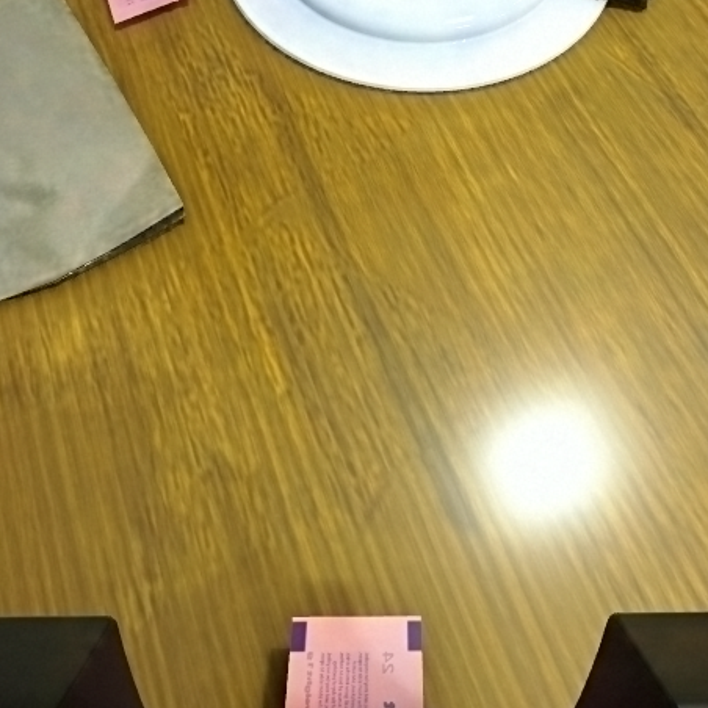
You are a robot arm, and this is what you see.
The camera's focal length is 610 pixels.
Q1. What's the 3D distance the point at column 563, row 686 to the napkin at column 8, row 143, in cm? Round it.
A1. 29 centimetres.

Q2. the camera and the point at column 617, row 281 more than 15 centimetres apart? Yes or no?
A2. Yes.

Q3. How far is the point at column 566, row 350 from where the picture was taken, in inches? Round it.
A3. 8 inches.

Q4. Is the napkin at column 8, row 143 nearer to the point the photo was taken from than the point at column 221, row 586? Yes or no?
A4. No.

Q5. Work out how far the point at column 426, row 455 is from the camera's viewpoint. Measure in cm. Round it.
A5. 20 centimetres.

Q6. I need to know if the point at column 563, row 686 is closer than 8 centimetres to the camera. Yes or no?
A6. No.

